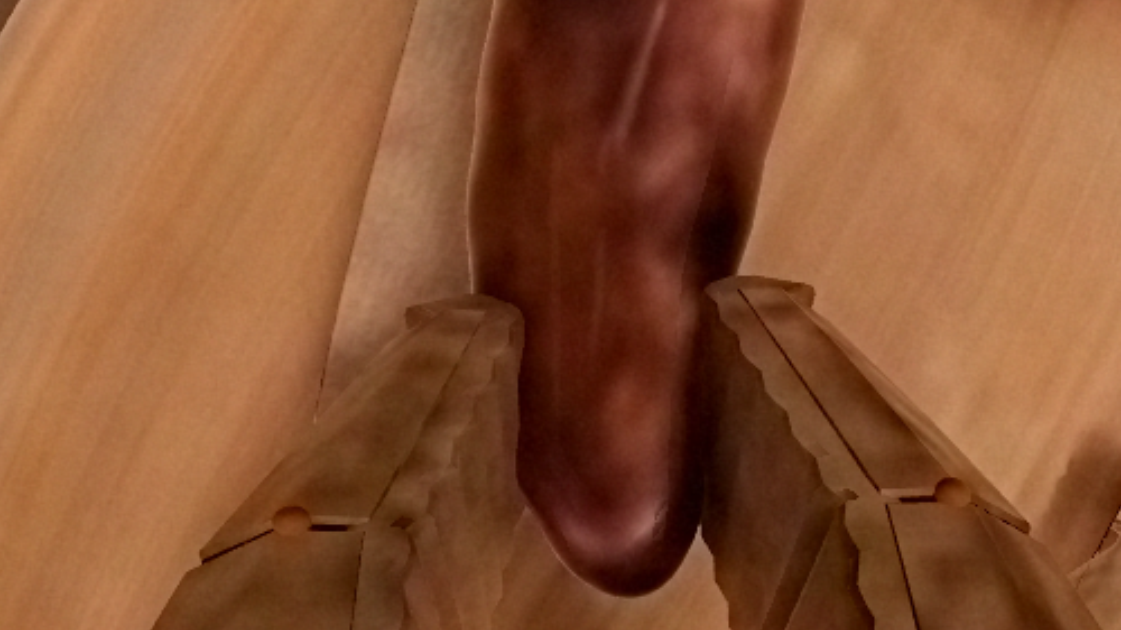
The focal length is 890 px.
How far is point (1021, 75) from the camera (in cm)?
19.1
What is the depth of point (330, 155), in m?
0.18
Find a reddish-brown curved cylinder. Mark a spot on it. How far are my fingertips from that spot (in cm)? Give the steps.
Where the fingertips would meet: pixel (607, 332), depth: about 11.5 cm
Reddish-brown curved cylinder: pixel (637, 128), depth: about 9.2 cm
Ahead = object depth - fingertip depth = 9.2 - 11.5 = -2.3 cm
Right of the fingertips: about 0.2 cm
Down from the fingertips: about -2.4 cm
Straight-line distance = sqrt(ahead^2 + right^2 + down^2) = sqrt((-2.3)^2 + 0.2^2 + (-2.4)^2) = 3.3 cm
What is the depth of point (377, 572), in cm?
6.2
